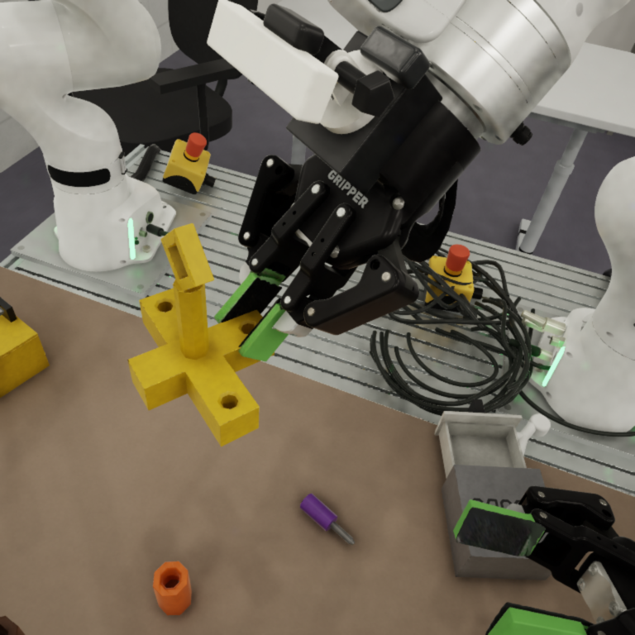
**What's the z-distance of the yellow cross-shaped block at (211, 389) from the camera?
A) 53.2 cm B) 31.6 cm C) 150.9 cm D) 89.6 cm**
B

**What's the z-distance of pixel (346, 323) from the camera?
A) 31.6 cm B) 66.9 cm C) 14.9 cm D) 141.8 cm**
A

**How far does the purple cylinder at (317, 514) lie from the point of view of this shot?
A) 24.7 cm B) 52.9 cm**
B

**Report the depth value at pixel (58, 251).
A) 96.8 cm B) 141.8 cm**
A

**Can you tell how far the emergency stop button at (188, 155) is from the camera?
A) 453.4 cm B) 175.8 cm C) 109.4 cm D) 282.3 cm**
C

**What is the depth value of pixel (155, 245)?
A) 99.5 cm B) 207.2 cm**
A

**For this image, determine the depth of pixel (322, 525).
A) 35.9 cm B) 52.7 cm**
B

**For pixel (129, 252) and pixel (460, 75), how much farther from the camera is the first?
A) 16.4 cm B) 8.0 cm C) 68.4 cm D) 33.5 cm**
C

